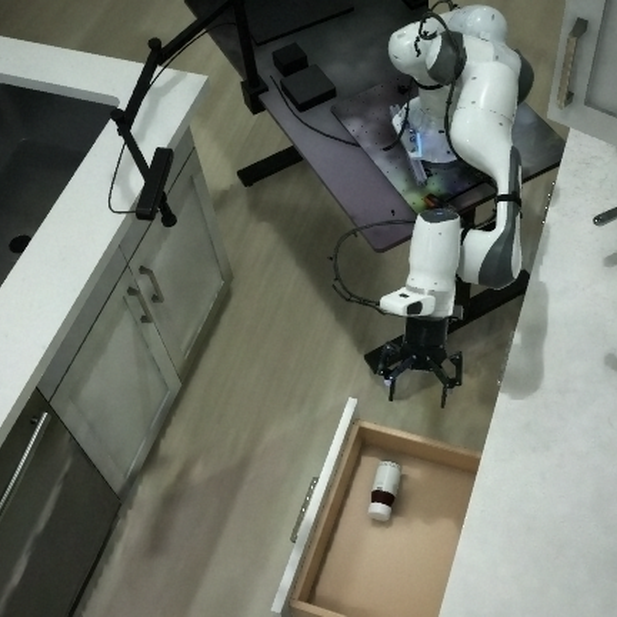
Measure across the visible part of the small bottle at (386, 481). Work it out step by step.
True size ≈ 8.9 cm
Edge pixels: (381, 503), (391, 461)
Apparent size = √((391 − 381)² + (503 − 461)²) = 43 px
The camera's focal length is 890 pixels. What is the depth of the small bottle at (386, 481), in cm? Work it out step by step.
Distance from the camera = focal length × true size / apparent size = 890 × 8.9 / 43 = 184.2 cm
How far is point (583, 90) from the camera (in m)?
1.343
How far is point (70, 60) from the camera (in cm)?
235.8
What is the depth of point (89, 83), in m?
2.305
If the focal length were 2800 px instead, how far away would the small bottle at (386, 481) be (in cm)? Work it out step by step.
Distance from the camera = focal length × true size / apparent size = 2800 × 8.9 / 43 = 579.5 cm
